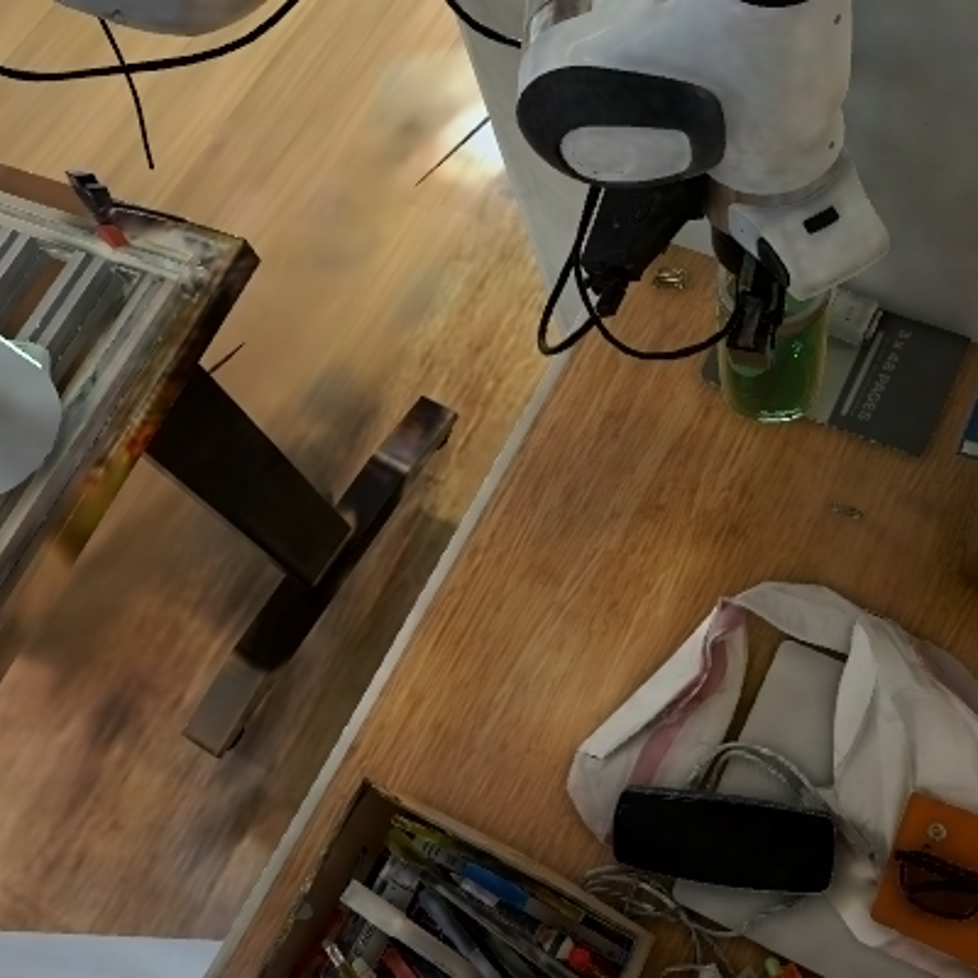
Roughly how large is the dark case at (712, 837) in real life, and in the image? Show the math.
Real size ≈ 16.6 cm
Edges: (611, 823), (835, 856)
Size in pixels = √((835 - 611)² + (856 - 823)²) = 226 px
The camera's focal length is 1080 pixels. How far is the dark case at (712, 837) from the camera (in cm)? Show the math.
Distance = focal length × real size / size in pixels = 1080 × 16.6 / 226 = 79.3 cm
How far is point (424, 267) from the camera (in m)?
1.988
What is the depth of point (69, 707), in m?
1.714
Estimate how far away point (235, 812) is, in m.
1.622
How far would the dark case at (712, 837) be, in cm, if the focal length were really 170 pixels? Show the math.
Distance = focal length × real size / size in pixels = 170 × 16.6 / 226 = 12.5 cm
